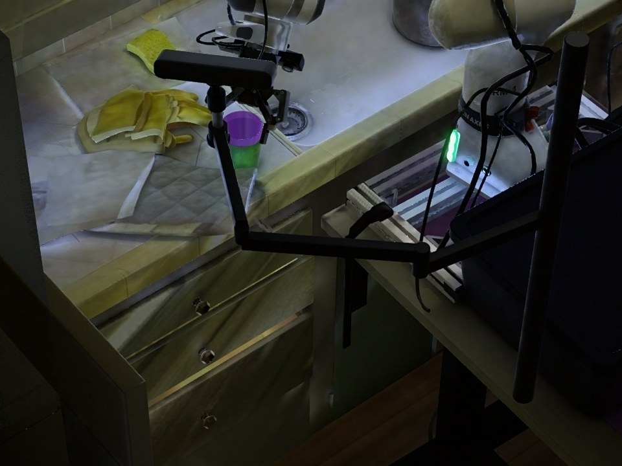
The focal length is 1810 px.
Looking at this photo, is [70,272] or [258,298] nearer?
[70,272]

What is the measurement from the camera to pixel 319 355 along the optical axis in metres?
3.752

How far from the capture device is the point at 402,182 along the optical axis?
324.0 centimetres

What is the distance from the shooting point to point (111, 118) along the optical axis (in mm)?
3343

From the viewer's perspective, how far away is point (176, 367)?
338.6 cm

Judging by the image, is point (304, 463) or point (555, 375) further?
point (304, 463)

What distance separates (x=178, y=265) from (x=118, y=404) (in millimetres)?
1799

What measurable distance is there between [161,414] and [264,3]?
0.838m

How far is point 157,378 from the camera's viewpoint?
336.7 cm

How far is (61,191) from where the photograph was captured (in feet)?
10.700

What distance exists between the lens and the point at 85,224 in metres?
3.192

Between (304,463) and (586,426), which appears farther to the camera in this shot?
(304,463)

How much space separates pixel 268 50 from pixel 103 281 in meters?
0.510

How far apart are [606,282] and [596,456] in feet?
0.906

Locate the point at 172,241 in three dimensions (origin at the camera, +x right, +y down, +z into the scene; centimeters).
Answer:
(-24.5, 1.5, 318.2)

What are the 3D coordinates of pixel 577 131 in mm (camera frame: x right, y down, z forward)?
(460, -175, 3130)

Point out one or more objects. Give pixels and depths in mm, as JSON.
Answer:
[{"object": "paper towel", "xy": [72, 181], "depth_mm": 3276}, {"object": "grey quilted cloth", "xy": [166, 184], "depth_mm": 3255}, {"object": "black cord", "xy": [608, 58], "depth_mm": 3212}, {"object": "yellow rubber gloves", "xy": [133, 106], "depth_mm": 3347}]

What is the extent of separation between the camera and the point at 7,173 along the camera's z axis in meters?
1.368
